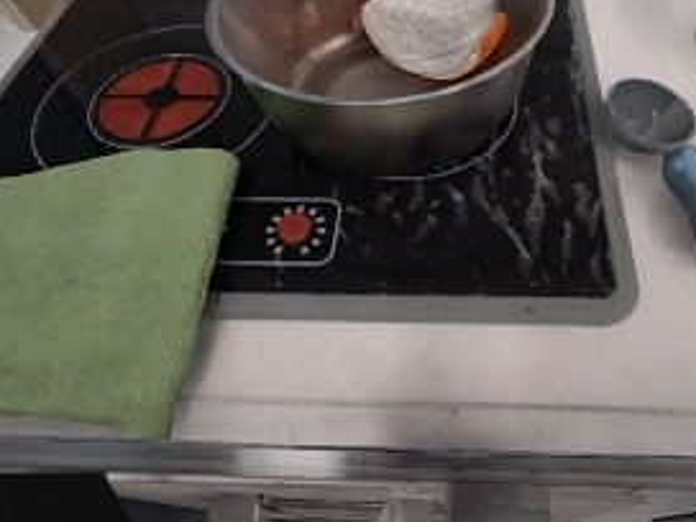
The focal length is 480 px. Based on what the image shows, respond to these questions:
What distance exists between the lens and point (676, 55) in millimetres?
196

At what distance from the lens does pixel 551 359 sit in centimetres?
14.2

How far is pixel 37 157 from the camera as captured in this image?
237 mm

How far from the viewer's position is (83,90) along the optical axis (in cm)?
25.6

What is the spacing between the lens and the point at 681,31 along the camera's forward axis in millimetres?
203

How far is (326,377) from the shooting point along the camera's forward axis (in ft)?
0.521

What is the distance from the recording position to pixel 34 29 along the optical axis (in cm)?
29.7

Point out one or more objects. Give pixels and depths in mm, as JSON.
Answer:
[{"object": "green napkin", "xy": [111, 333], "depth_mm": 171}, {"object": "silver metal bowl", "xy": [262, 31], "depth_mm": 207}]

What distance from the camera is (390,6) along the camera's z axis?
0.195 meters
